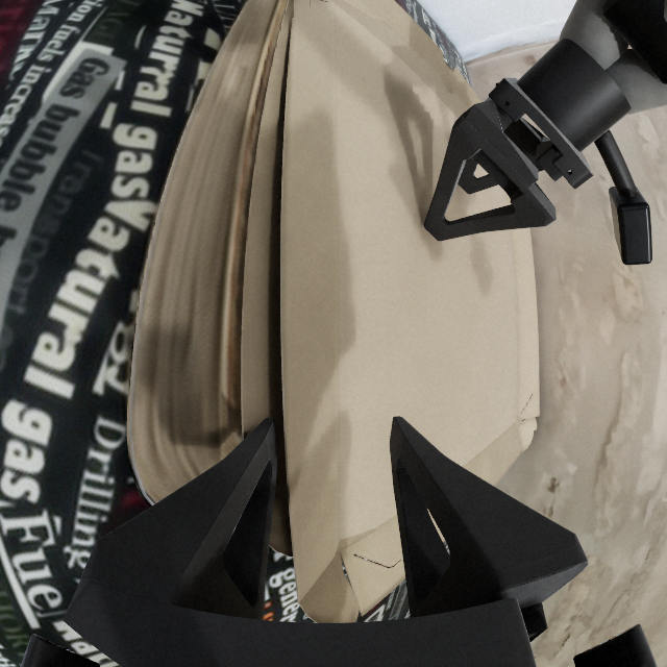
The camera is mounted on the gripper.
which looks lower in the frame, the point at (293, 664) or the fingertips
The point at (293, 664).
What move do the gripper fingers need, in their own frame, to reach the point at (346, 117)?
Right 0.8 cm, up 11.5 cm, forward 10.1 cm.
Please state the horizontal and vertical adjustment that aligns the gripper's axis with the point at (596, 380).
Right 34.9 cm, down 12.9 cm.
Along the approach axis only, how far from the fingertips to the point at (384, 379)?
4.8 cm.
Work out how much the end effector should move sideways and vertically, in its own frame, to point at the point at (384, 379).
Right 2.5 cm, down 1.2 cm.
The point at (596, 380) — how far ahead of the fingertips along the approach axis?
18.5 cm.
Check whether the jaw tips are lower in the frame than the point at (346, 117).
Yes.
